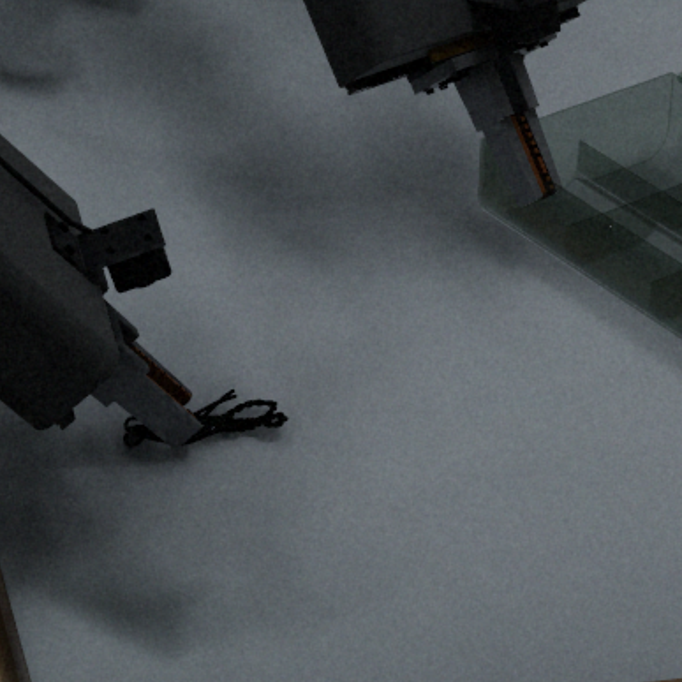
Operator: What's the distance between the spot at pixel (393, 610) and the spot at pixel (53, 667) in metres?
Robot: 0.14 metres
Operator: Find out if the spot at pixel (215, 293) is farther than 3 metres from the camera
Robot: no
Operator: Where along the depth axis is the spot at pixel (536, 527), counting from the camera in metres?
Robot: 1.43 metres
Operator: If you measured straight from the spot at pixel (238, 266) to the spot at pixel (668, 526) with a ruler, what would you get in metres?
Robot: 0.27 metres
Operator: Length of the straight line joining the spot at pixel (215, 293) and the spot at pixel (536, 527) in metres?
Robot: 0.22 metres
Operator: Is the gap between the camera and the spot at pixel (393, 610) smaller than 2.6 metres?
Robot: yes
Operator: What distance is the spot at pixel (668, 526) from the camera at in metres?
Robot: 1.43 metres
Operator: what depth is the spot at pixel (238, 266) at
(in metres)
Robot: 1.59 metres
